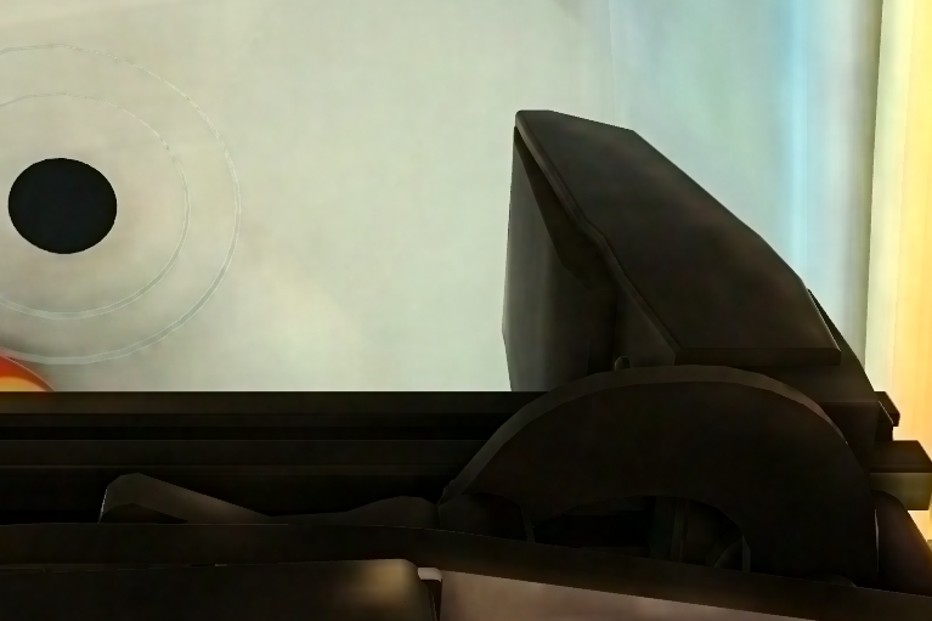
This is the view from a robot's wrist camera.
Compared with the jaws, point (732, 135) is off to the right.
Relative to the end effector, point (118, 28) falls on the left.
The fingertips would draw level with point (118, 28) after a forward move of 9.2 cm.
